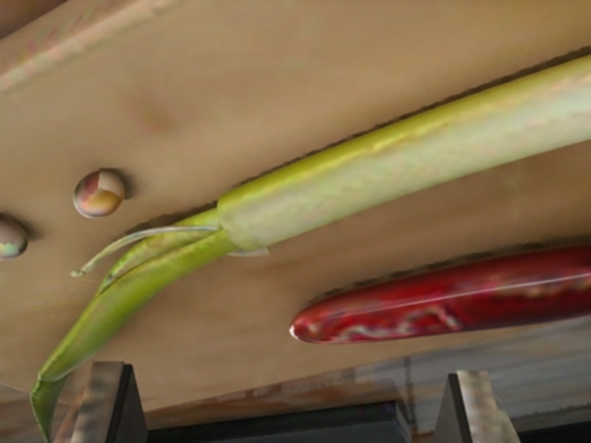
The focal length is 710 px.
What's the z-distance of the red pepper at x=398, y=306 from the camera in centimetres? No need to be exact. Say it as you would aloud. Twenty-four centimetres
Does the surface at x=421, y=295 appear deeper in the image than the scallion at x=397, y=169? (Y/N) Y
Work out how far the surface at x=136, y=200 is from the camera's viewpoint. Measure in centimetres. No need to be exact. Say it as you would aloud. Twenty-one centimetres
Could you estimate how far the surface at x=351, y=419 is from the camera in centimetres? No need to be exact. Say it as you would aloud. Forty-five centimetres
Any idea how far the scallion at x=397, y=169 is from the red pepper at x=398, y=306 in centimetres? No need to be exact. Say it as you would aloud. Eight centimetres
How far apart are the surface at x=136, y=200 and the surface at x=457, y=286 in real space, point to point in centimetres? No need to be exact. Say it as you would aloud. Eleven centimetres
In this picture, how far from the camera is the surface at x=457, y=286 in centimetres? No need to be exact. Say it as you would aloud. Twenty-three centimetres
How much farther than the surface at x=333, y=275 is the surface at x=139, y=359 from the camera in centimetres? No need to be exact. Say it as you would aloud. Seven centimetres
